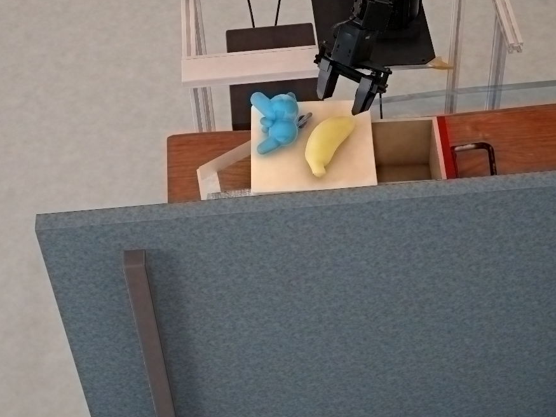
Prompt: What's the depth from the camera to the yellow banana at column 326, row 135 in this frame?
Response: Somewhere near 1.43m.

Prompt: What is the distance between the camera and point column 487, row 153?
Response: Point column 487, row 153 sits about 1.58m away.

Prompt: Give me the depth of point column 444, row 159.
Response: Depth: 1.46m.

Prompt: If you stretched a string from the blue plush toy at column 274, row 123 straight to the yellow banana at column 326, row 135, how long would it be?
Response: They're about 0.07m apart.

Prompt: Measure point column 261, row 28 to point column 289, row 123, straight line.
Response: 0.75m or so.

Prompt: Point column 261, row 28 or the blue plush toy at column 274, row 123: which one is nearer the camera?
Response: The blue plush toy at column 274, row 123 is closest.

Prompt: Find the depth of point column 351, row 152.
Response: It's about 1.45m away.

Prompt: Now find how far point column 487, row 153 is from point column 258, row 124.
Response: approx 0.32m

